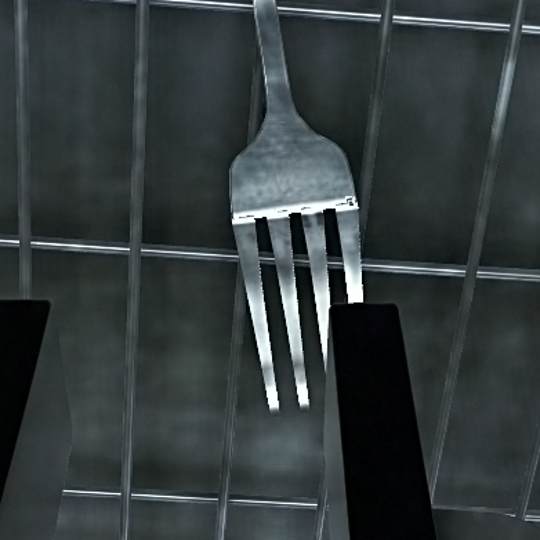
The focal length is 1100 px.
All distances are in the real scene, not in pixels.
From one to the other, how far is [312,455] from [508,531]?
0.232 meters

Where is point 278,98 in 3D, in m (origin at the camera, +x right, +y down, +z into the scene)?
(0.002, -0.037, 0.240)

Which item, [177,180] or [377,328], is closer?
[377,328]

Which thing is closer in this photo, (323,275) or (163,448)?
(323,275)

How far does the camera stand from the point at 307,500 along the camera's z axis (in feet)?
0.996

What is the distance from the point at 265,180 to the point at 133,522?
132 mm

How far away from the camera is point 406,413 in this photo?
101 millimetres

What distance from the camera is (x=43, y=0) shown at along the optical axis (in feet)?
0.871

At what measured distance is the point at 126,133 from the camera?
281 millimetres

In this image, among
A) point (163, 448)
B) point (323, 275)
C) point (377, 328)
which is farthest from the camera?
point (163, 448)

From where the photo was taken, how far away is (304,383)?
27.1 cm

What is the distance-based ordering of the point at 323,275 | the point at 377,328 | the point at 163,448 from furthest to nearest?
the point at 163,448, the point at 323,275, the point at 377,328

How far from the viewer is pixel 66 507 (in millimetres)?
332

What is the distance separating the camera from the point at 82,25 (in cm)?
26.9

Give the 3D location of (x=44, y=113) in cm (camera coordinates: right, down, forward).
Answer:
(-5.7, -3.9, 27.9)

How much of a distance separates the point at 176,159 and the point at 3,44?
0.167ft

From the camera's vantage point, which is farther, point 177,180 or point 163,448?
point 163,448

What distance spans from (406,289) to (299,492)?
2.90 inches

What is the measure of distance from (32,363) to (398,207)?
19.3 centimetres

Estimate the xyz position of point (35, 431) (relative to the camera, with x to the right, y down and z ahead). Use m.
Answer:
(-0.023, 0.016, 0.106)

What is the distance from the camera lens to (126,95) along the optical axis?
10.90 inches

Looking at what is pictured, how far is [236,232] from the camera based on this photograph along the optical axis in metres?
0.262

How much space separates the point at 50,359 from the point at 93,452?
0.217m
